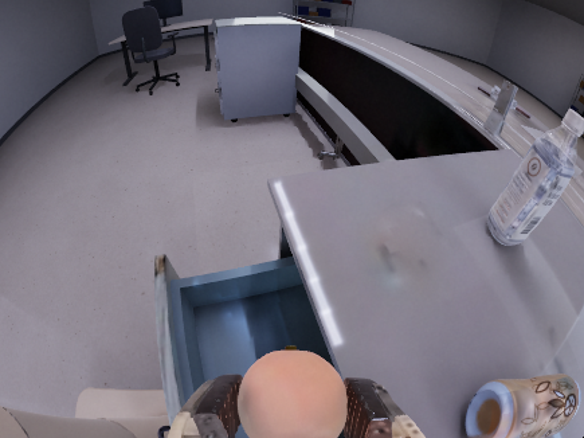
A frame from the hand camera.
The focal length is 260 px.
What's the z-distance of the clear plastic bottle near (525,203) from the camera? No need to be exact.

22 centimeters

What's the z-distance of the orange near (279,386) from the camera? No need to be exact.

9 centimeters

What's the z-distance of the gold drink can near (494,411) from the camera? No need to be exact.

12 centimeters

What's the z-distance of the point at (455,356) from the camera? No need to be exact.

19 centimeters

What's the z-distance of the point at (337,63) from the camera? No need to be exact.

152 centimeters

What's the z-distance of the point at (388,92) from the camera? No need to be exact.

114 centimeters

